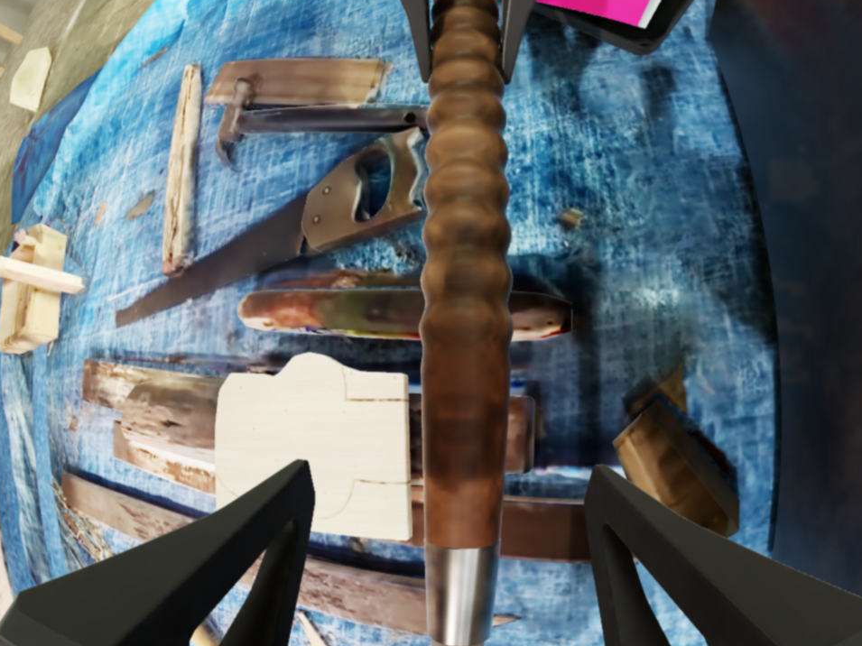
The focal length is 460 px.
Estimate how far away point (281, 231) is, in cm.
45.8
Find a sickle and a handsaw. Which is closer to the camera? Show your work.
Sickle: at (476, 406), depth ≈ 14.2 cm
Handsaw: at (342, 203), depth ≈ 42.9 cm
Compare the depths: 14.2 < 42.9
Closer to the camera: sickle
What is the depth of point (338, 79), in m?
0.479
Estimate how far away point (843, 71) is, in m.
0.148
